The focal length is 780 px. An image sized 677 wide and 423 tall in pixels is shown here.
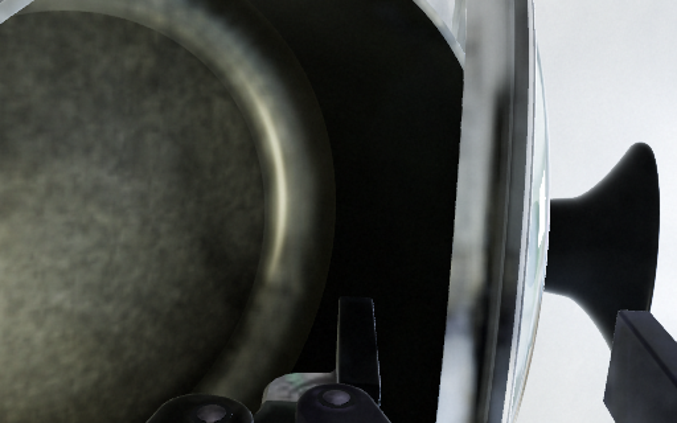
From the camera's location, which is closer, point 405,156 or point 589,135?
point 405,156

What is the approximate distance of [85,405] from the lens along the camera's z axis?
217 mm

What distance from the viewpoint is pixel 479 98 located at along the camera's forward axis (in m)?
0.163

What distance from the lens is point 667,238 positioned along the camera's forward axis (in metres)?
0.496

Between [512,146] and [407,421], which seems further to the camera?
[407,421]

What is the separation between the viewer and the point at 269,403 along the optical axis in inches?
4.97

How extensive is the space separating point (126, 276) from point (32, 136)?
48 millimetres

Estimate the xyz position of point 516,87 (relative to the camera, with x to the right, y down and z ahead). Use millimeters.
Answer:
(35, -25, 156)

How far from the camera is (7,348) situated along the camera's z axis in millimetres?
197

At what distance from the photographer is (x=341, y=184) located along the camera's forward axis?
241mm

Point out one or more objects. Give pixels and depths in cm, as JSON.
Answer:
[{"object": "clear glass lid", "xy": [500, 187], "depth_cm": 15.7}]

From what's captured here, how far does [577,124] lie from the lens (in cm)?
38.0

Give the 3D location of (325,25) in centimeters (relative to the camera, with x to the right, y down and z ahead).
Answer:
(-0.3, -4.6, 19.5)

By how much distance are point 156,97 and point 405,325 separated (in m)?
0.095

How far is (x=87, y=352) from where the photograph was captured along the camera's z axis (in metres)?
0.213

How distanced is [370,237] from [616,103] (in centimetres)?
22.2

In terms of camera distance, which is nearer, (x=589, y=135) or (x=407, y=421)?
(x=407, y=421)

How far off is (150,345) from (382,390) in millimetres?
69
